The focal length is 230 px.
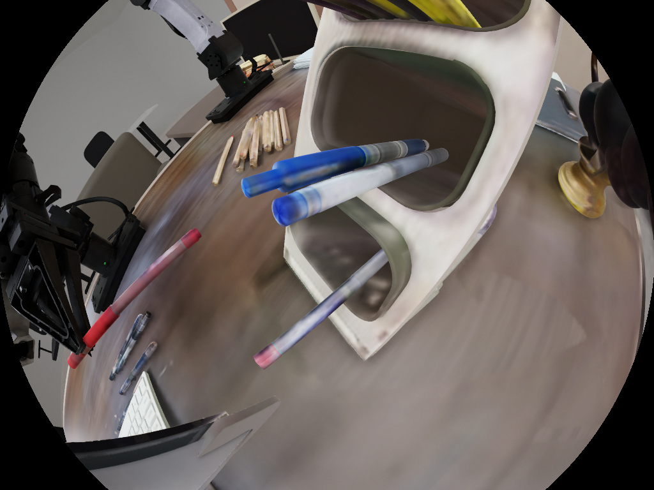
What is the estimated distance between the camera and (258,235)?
220 millimetres

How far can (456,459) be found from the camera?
0.084m

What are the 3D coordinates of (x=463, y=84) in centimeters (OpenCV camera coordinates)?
(5.3, -6.2, 6.1)

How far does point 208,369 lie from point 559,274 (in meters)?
0.316

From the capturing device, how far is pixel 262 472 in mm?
112

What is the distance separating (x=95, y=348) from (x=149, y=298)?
0.848ft

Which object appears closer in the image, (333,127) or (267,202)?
(333,127)

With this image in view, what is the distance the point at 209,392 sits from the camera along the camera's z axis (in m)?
0.158

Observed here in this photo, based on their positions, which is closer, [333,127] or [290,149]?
[333,127]

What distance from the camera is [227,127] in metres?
0.388

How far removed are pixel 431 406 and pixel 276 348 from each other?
0.358 feet

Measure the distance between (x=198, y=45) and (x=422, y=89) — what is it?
0.471m

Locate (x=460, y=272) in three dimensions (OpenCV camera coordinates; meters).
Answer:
(0.097, 0.020, 0.145)

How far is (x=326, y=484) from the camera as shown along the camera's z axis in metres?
0.099

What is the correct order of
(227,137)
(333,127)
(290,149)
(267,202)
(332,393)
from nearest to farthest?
(333,127) → (332,393) → (267,202) → (290,149) → (227,137)

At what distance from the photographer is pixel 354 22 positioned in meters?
0.062

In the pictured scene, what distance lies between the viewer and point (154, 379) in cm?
17.9

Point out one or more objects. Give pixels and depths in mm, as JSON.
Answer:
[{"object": "clear pen", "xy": [353, 184], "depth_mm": 68}, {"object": "blue click pen", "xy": [315, 163], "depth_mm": 73}]
